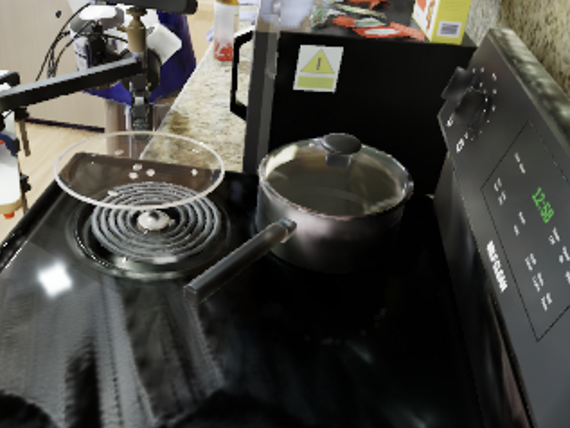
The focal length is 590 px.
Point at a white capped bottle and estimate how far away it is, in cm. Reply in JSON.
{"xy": [231, 15], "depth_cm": 150.0}
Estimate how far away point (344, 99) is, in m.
0.939
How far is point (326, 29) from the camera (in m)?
0.913
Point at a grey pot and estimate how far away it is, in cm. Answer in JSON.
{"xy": [342, 247], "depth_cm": 72.0}
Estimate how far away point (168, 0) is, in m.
0.820
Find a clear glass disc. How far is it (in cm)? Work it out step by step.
Position in the image: (169, 160)
Edge pixels: (53, 170), (224, 170)
Size in the image = 224 − 53 = 171 px
Actual size ≈ 25.6 cm
Distance = focal length × actual size ÷ size in the image = 590 × 25.6 ÷ 171 = 88.3 cm
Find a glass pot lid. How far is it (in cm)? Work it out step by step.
Position in the image: (313, 171)
Edge pixels: (261, 176), (409, 176)
Size in the image = 409 − 261 = 148 px
Actual size ≈ 19.9 cm
Distance = focal length × actual size ÷ size in the image = 590 × 19.9 ÷ 148 = 79.3 cm
